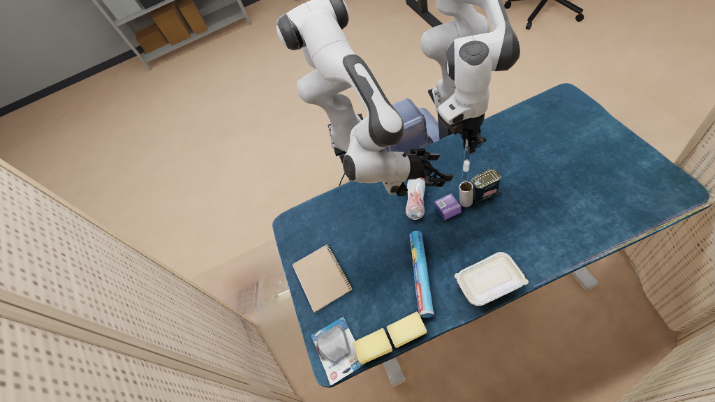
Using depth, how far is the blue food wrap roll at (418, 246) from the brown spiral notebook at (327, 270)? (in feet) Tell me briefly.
The distance is about 1.1 ft.

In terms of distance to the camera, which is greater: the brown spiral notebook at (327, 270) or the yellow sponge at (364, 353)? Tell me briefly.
Farther: the brown spiral notebook

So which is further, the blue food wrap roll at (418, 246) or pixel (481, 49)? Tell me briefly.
The blue food wrap roll at (418, 246) lies farther out.

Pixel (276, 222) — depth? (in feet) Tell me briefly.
Approximately 5.0 ft.

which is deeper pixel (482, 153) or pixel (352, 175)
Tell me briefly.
I think pixel (482, 153).

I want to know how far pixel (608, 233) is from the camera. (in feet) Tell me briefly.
Approximately 3.9 ft.

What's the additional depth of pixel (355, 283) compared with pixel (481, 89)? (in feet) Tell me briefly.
Roughly 1.3 ft.

